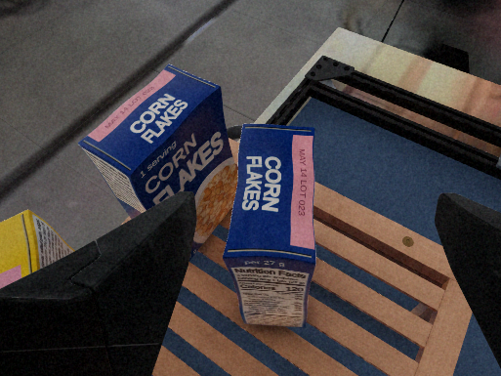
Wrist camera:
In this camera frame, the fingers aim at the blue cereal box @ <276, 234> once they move down.
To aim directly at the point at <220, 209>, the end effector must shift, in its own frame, down.
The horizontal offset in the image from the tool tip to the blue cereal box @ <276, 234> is 1.2 centimetres left.
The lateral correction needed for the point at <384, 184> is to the right.
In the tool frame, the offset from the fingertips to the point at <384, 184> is 13.0 centimetres right, 17.8 centimetres down and 36.7 centimetres forward.
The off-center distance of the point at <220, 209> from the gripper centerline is 5.6 centimetres left.
